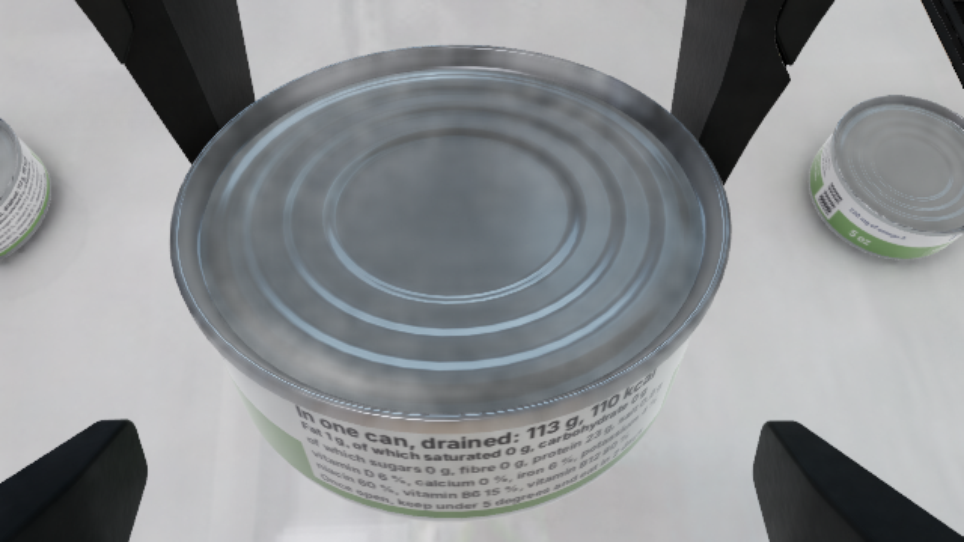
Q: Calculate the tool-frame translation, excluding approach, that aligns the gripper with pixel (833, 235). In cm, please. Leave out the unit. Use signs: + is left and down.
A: (-19.6, 8.8)
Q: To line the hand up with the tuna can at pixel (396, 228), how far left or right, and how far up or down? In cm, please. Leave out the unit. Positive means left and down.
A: (1.0, -2.3)
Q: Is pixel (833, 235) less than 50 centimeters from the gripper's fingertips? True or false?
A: true
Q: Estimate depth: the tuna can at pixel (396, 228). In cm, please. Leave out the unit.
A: 10.8
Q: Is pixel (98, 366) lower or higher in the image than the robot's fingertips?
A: higher
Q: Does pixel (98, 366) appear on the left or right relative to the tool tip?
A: left
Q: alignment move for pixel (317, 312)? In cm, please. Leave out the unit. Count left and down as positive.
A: (1.9, -1.8)
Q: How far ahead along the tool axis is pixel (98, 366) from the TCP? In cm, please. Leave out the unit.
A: 20.7
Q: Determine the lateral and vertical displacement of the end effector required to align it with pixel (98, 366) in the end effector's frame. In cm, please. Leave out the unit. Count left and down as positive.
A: (18.7, 13.2)
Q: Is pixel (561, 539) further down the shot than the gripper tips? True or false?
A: true
